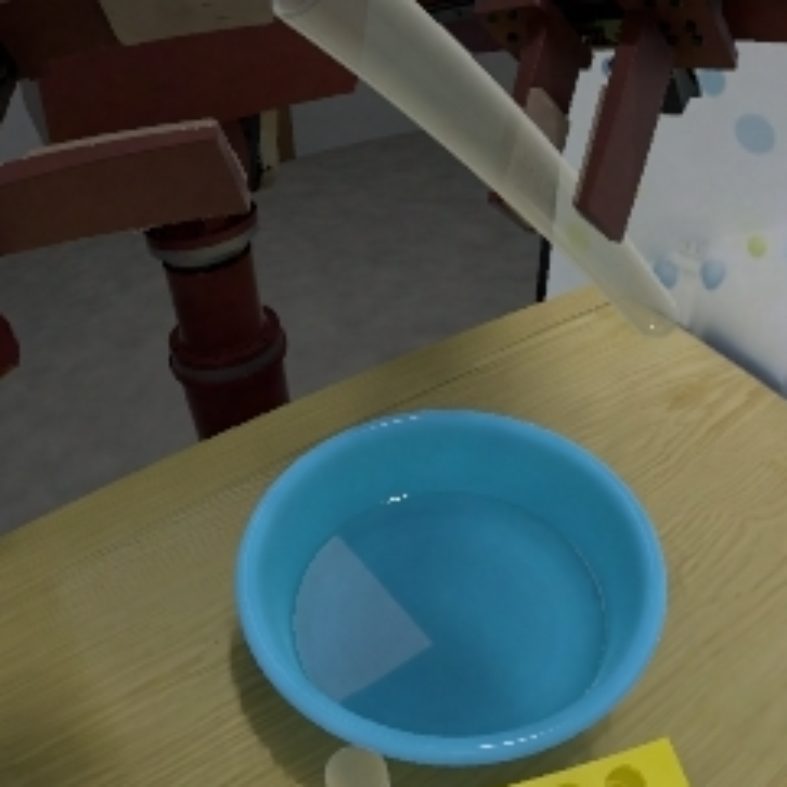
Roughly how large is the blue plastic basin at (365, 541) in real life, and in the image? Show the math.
Physical span ≈ 26.1 cm
Edge pixels: (234, 586), (665, 586)
Span in the image = 665 - 234 = 431 px
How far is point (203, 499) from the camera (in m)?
0.556
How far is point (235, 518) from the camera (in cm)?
53.9
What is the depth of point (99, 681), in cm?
43.4
